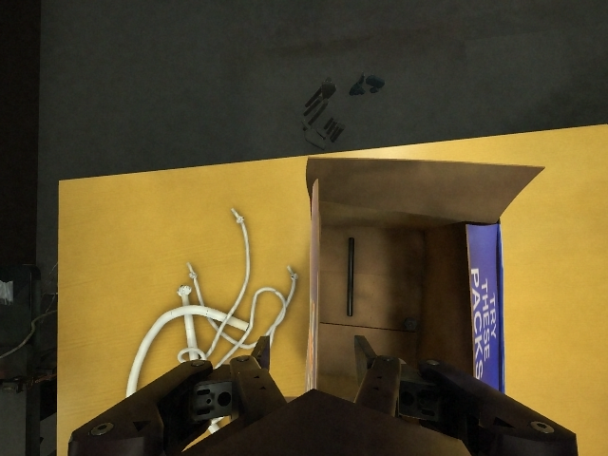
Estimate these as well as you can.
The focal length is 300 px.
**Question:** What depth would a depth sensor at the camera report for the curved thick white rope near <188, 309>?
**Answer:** Approx. 476 mm.

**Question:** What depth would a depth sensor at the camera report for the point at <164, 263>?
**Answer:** Approx. 516 mm.

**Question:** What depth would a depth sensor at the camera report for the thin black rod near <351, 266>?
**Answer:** Approx. 477 mm.

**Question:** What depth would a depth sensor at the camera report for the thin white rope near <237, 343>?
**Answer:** Approx. 479 mm.

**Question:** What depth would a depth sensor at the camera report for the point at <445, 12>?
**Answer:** Approx. 1540 mm.

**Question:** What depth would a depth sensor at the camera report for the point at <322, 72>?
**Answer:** Approx. 1564 mm.

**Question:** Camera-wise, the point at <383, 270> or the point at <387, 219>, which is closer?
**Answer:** The point at <387, 219>.

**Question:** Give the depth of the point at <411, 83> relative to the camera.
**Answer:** Approx. 1520 mm.

